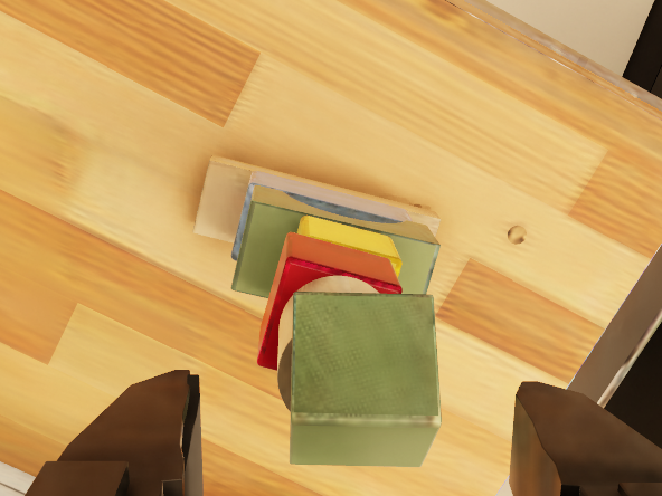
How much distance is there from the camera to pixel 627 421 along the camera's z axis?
64.9cm

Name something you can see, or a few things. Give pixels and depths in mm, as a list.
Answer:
- red cube [302,257]: 217 mm

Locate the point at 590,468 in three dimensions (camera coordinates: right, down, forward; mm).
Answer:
(35, 30, 119)

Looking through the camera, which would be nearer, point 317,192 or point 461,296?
point 317,192

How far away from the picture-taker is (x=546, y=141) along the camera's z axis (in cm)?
34.4

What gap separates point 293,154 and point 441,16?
0.075m

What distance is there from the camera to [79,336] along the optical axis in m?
0.355

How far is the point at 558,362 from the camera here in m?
0.366

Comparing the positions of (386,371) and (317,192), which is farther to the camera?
(317,192)

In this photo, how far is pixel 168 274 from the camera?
1.150 ft

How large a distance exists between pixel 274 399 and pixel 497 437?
0.095 m

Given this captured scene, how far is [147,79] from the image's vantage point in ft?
1.089

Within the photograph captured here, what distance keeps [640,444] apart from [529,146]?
22.9cm

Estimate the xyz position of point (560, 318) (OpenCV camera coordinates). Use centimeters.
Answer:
(9.3, 2.9, 36.2)

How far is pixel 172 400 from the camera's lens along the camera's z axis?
13.5 cm

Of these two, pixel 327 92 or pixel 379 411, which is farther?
pixel 327 92

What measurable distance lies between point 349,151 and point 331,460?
0.172 meters

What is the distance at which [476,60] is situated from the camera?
336mm
